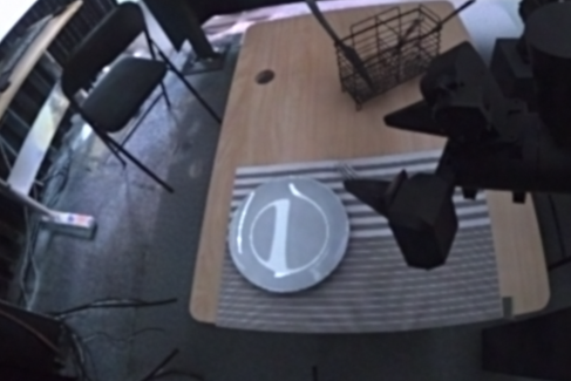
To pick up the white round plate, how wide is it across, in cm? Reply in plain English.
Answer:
The width of the white round plate is 20 centimeters.
